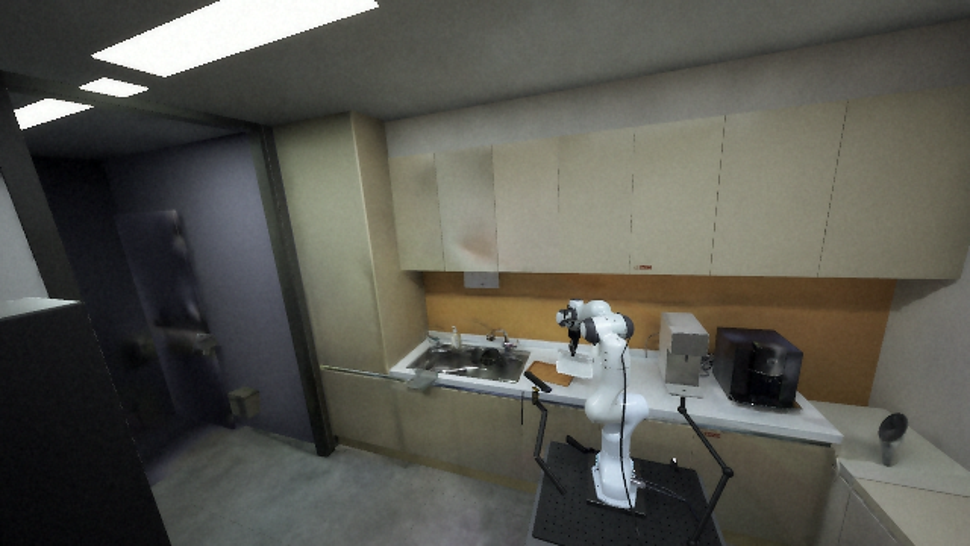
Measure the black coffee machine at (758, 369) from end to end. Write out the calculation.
Physical size ~ 44.2 cm
Edges: (756, 406), (761, 329)
Size in pixels = sqrt((761 - 756)**2 + (406 - 329)**2) = 77 px
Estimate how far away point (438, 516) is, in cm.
208.7
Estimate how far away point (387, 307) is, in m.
2.282
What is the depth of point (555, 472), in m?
1.451
